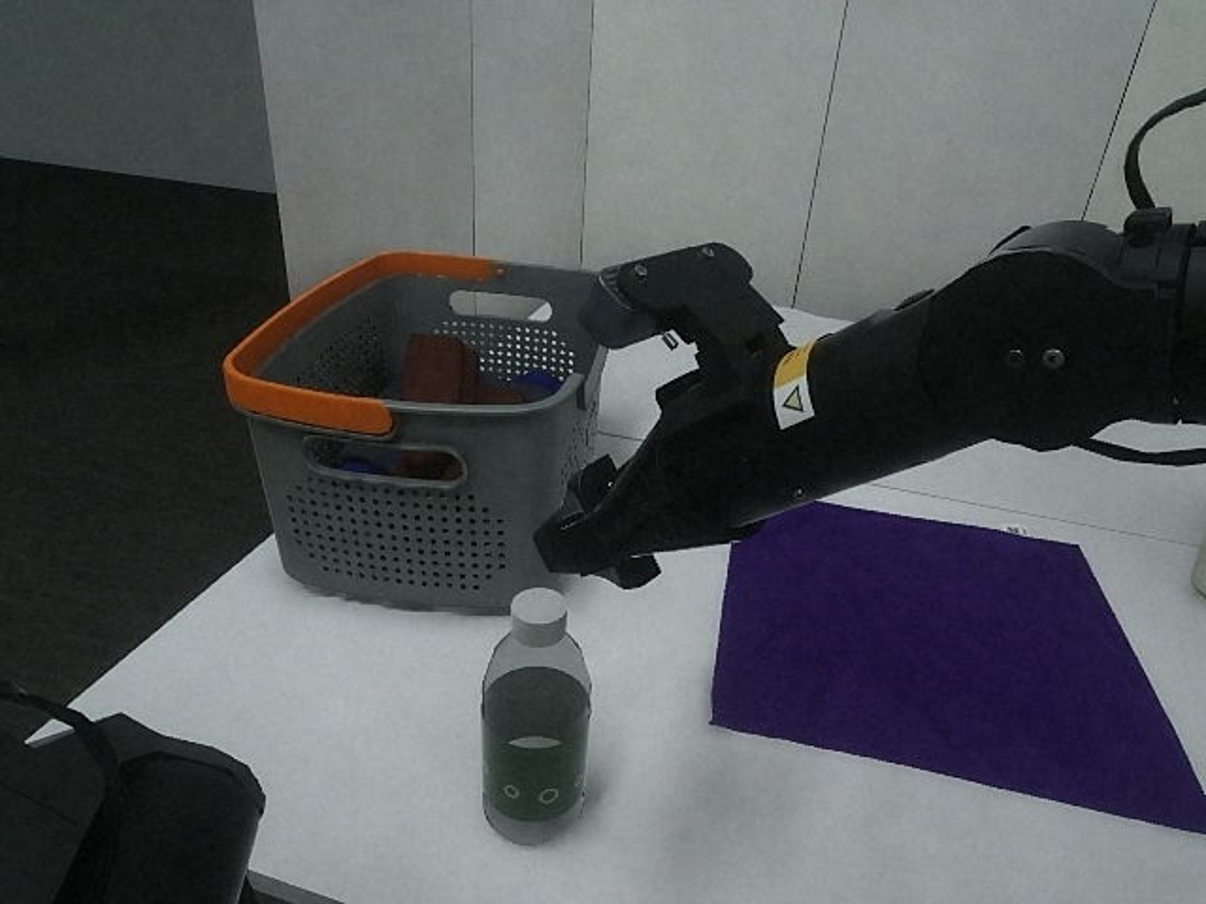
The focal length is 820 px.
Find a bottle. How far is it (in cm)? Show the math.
Position in the image: (530, 673)
Edges: (480, 716), (589, 716)
Apparent size = 589 - 480 = 109 px
True size ~ 6.0 cm
Distance = focal length * true size / apparent size = 820 * 6.0 / 109 = 45.1 cm
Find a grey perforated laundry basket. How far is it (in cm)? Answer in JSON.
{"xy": [368, 324], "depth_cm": 84.5}
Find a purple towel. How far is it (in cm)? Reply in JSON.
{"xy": [1003, 660], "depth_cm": 64.9}
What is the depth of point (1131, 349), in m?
0.216
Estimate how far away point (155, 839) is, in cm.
26.3
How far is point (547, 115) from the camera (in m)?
1.278
